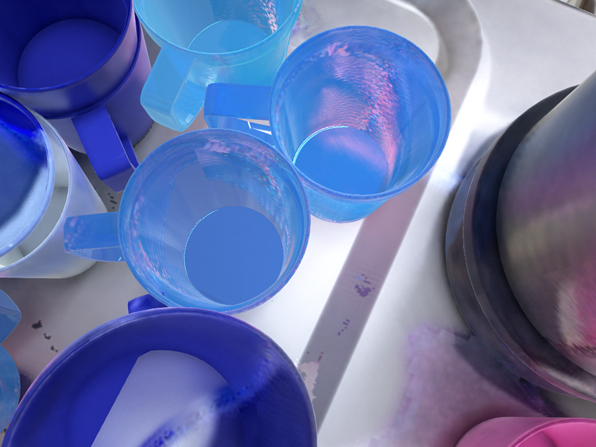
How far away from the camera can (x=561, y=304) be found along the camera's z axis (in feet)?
0.813

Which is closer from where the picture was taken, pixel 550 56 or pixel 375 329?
pixel 375 329

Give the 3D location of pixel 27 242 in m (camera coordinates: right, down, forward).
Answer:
(-0.156, 0.011, 0.369)

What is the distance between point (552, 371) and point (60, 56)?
29.5cm

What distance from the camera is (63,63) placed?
34.6cm

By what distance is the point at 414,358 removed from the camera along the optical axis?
351 millimetres

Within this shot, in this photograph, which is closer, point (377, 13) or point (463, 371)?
point (463, 371)

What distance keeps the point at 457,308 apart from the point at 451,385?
42 millimetres

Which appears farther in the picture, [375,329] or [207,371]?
[375,329]

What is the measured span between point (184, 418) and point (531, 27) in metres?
0.304

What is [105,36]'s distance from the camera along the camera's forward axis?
0.350 metres

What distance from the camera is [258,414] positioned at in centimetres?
26.2

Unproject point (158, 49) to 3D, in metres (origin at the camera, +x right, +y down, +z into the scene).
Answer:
(-0.086, -0.107, 0.395)

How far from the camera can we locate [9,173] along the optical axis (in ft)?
0.887

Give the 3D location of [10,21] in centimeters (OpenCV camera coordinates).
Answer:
(-14.5, -10.2, 32.3)

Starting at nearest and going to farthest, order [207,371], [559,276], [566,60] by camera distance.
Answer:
[559,276] → [207,371] → [566,60]

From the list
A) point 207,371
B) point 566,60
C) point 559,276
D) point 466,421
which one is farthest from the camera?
point 566,60

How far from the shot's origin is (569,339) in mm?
263

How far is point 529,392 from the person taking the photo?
34.9cm

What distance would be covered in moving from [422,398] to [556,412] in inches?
2.87

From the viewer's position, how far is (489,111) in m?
0.380

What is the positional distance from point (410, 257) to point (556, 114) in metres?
0.129

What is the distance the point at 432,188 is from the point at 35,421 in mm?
240
